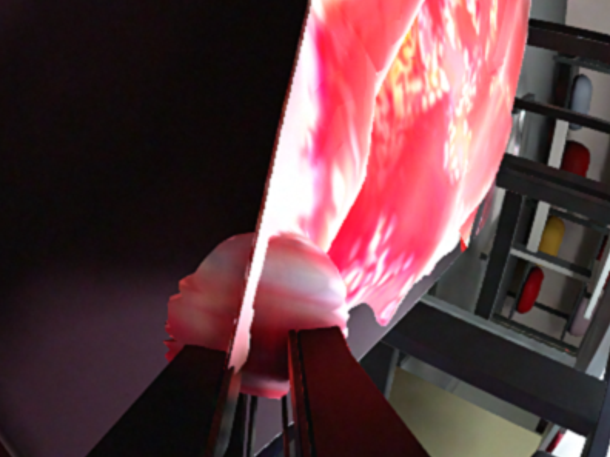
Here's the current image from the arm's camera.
greater camera distance (the point at column 544, row 186, the red fabric seen at column 390, row 94) = the point at column 544, row 186
the point at column 302, row 326 depth from viewpoint = 77 mm
depth order the point at column 305, row 228 vs the point at column 535, row 25 - farther = the point at column 535, row 25
lens-to-point at column 479, row 25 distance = 189 mm
sensor-to-point at column 370, row 180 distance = 159 mm
the point at column 231, row 368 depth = 66 mm
